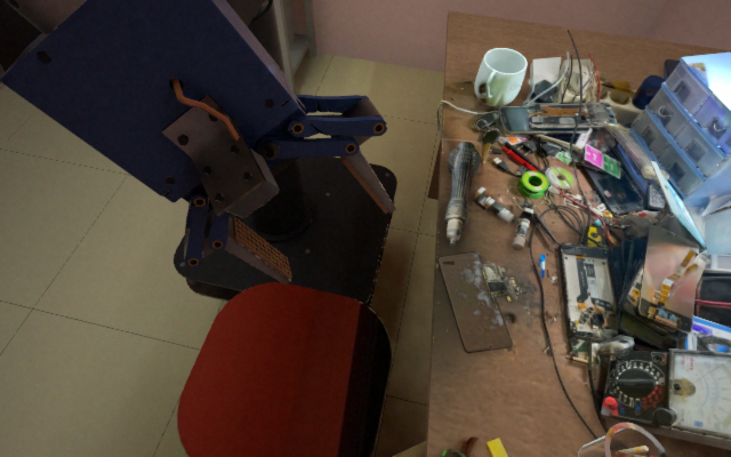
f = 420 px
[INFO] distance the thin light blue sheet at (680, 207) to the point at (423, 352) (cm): 87.9
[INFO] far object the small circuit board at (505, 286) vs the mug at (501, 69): mug
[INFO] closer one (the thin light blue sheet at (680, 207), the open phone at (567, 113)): thin light blue sheet
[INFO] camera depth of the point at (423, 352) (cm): 135.0
